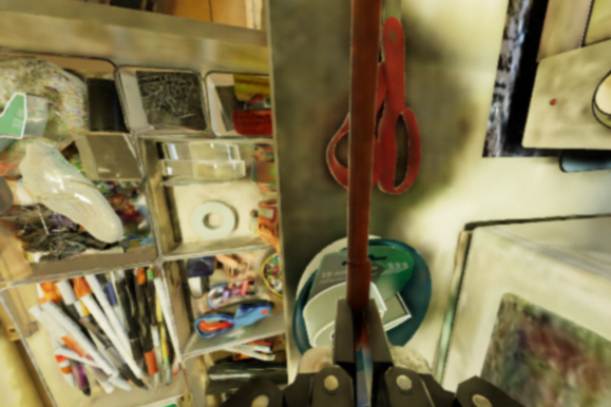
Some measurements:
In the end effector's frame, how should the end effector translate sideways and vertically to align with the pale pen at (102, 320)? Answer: left by 0.313 m, then down by 0.133 m
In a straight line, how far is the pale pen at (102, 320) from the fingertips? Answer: 0.378 m
